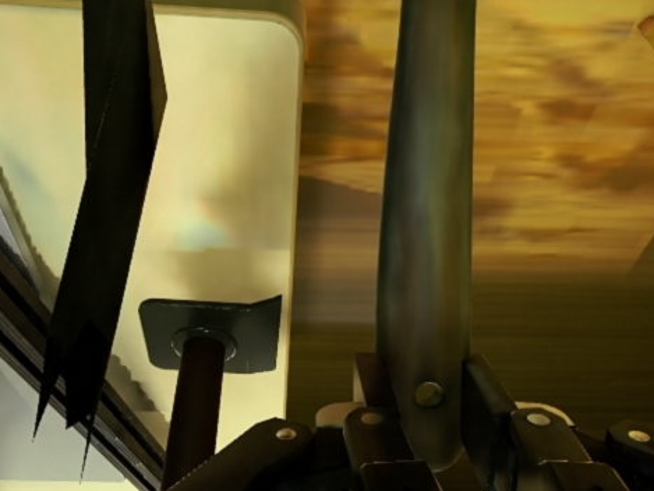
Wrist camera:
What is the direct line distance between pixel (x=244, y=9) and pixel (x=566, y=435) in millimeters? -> About 175 millimetres apart.
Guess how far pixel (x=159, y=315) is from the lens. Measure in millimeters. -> Pixel (x=159, y=315) sits about 342 millimetres away.
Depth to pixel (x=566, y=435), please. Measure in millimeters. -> 114 millimetres.
